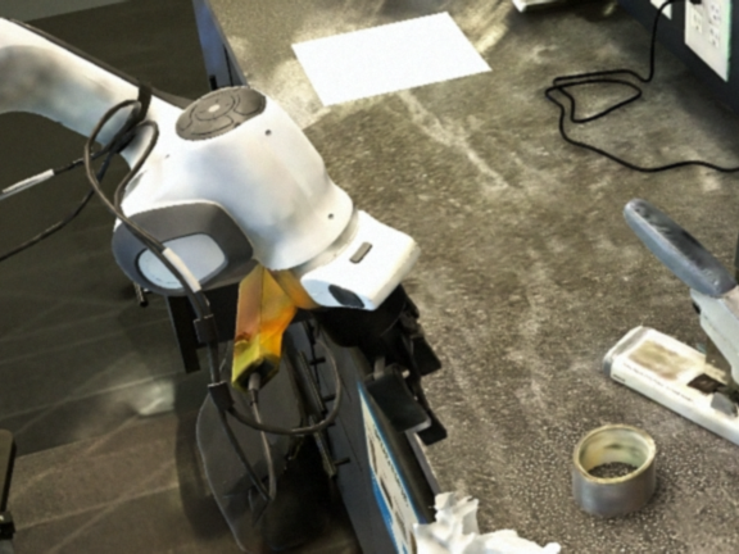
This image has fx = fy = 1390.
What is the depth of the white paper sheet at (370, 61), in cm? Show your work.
Real size ~ 26.3 cm
Opposite edges: (307, 75), (468, 41)
Size in the image = sqrt((468 - 307)**2 + (75 - 41)**2) = 165 px
Distance = focal length * real size / size in the image = 1390 * 26.3 / 165 = 221.6 cm
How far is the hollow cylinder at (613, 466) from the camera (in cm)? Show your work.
Real size ~ 9.4 cm
Opposite edges: (613, 424), (613, 516)
Size in the image = 516 - 424 = 92 px
Distance = focal length * real size / size in the image = 1390 * 9.4 / 92 = 142.0 cm
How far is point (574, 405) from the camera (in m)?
1.52
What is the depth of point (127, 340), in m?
3.09
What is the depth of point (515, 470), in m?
1.45
